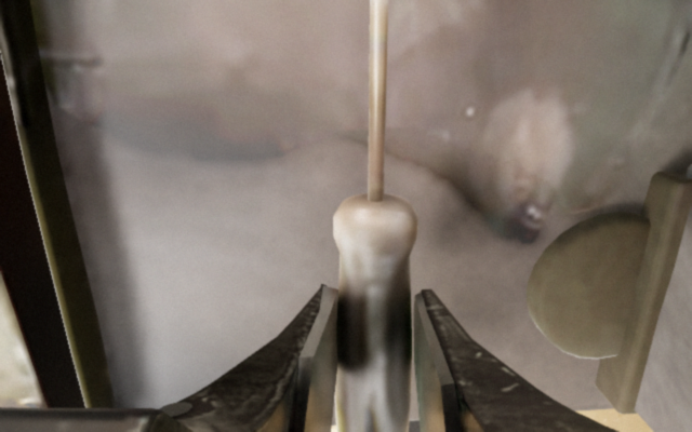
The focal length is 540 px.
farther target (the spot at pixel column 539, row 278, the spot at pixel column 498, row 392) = spot at pixel column 539, row 278
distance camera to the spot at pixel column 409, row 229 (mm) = 125
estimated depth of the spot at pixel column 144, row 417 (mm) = 35
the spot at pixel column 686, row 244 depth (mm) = 185
